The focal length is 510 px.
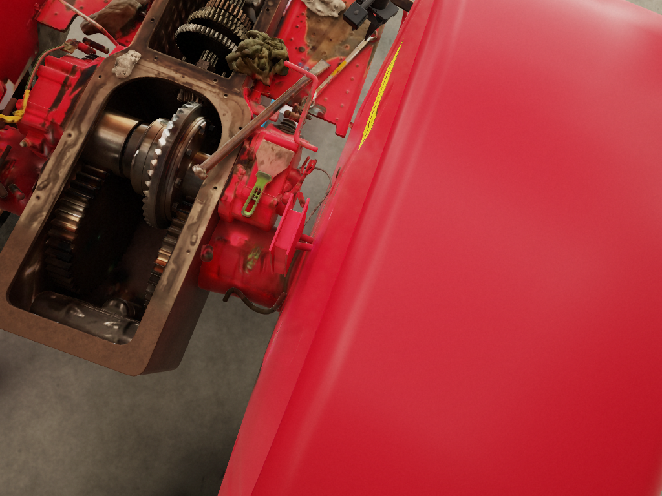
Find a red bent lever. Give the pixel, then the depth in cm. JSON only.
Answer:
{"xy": [305, 73], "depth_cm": 117.4}

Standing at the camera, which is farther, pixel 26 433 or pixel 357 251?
pixel 26 433

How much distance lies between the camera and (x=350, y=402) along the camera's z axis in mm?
461

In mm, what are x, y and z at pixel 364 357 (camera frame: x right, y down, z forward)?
(31, 100, 463)

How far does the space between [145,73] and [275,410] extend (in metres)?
0.942

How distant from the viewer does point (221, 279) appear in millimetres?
1245

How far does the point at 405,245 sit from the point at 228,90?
2.867 feet

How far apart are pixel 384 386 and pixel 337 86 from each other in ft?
3.289

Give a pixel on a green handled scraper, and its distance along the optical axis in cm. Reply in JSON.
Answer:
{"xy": [275, 165], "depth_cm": 116.7}

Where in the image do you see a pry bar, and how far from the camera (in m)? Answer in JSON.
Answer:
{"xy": [227, 149], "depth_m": 1.132}

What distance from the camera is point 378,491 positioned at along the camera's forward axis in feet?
1.517

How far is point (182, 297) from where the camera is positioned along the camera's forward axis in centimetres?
115.5

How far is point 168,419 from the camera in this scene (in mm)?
1869

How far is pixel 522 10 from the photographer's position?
1.905 feet

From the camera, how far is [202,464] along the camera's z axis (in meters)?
1.851

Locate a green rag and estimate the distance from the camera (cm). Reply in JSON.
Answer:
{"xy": [247, 57], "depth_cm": 120.5}

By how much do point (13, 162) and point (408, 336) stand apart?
3.781 feet

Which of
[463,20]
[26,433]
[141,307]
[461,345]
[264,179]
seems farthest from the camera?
[26,433]

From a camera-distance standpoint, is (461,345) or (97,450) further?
(97,450)

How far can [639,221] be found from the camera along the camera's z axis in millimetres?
510

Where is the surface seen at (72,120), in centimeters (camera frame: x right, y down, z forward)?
(-58.4, -28.8, 114.7)
